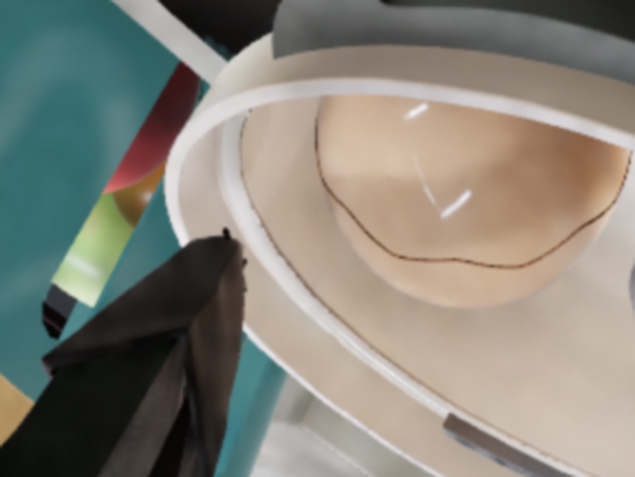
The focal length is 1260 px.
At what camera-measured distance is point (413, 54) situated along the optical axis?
0.370ft

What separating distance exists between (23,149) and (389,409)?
86 mm

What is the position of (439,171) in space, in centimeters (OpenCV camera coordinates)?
(1.4, -0.8, 14.9)

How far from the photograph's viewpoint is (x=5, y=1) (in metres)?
0.25

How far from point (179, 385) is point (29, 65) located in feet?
0.39

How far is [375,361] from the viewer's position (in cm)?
20.0

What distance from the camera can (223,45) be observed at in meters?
0.24

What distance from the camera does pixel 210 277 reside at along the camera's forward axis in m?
0.15

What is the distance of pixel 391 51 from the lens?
0.12m

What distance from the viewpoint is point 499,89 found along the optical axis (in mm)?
106

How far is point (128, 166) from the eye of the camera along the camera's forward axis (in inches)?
10.84

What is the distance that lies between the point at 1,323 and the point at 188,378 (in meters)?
0.10

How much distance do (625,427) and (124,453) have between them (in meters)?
0.10

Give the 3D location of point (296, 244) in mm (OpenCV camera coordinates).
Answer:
(-3, 1, 187)

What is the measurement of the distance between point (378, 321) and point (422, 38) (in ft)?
0.30

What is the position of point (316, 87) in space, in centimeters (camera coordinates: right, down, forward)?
(0.0, -1.4, 11.9)

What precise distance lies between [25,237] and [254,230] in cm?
7.0

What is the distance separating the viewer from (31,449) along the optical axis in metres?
0.12
